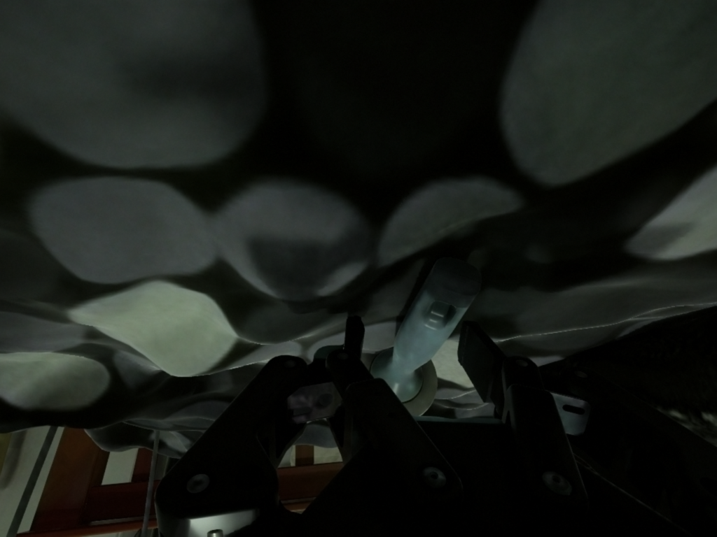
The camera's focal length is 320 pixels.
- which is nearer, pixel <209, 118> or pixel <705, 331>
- pixel <209, 118>
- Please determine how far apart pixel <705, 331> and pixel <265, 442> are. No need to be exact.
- 10 inches
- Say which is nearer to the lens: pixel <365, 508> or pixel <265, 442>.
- pixel <365, 508>
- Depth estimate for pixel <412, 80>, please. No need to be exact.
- 3 inches
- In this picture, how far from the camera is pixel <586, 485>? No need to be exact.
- 3 inches
